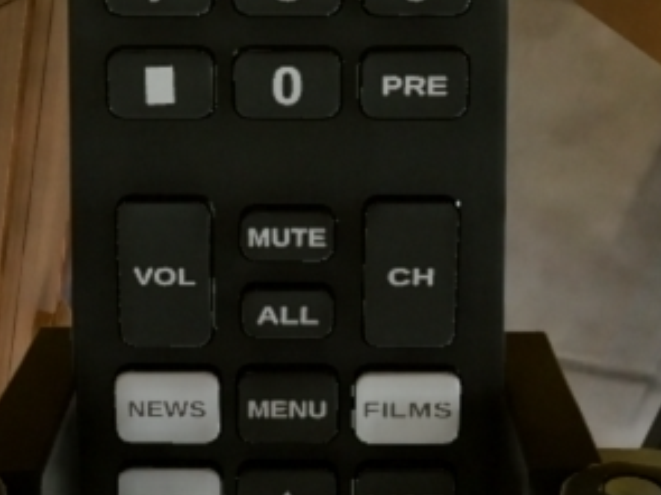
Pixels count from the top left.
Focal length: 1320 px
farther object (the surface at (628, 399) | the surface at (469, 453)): The surface at (628, 399)
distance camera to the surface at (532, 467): 119 mm
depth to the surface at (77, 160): 128 mm
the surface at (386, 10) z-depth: 123 mm
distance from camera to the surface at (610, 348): 1140 mm
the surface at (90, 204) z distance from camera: 129 mm
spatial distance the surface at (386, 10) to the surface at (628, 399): 1073 mm
